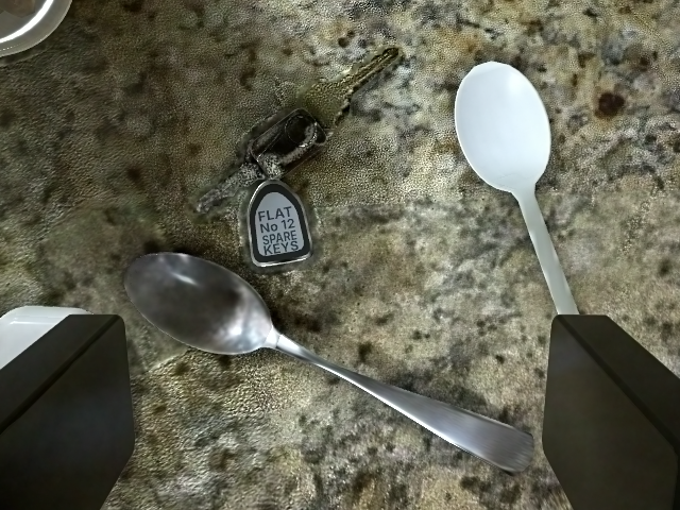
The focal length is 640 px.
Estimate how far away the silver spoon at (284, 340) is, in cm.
25.1
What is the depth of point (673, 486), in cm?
5.4
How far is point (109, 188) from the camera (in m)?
0.263
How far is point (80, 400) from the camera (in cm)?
7.3
